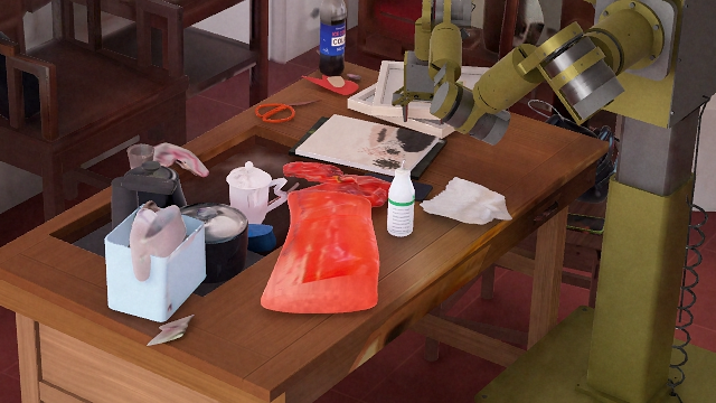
> From the camera's point of view, is the small crumpled scrap near column 179, row 325 or the small red packet near column 348, row 88 farther away?
small red packet
> How far from the camera would you say the white cloth near column 464, row 193 is (metres)? Leave out the unit.
3.71
> At what distance from the camera does the flat red package near column 341, row 237 appear (metres)? Leave out the unit.
3.45
> Estimate the camera's range to pixel column 646, row 47. Report lengths in metres. Leave out the unit.
3.32
> Which is nearer in depth, pixel column 578, row 282 or pixel column 611, row 273?
pixel column 611, row 273
> dist the white cloth near column 464, row 193 to the flat red package near column 341, row 237 (metres)? Leave out the unit.
0.38
> Depth estimate for pixel column 179, row 284, please. Report lengths in metres. Leave out the unit.
3.29
> I want to know how far the small crumpled scrap near column 179, row 325 is from the small red packet near column 348, row 88. Report lengths in metres. Leave out the unit.
1.12
